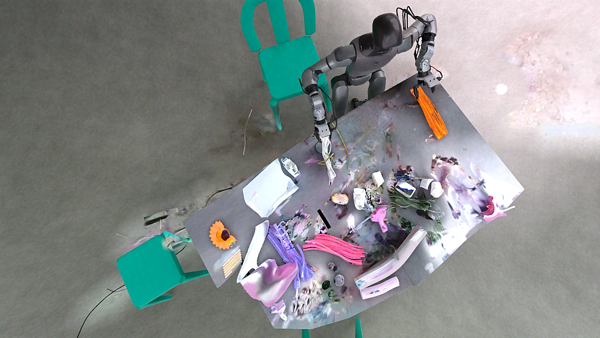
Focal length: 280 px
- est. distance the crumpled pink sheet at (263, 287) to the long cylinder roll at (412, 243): 0.74 m
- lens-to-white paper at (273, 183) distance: 1.48 m
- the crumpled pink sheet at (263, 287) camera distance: 1.35 m
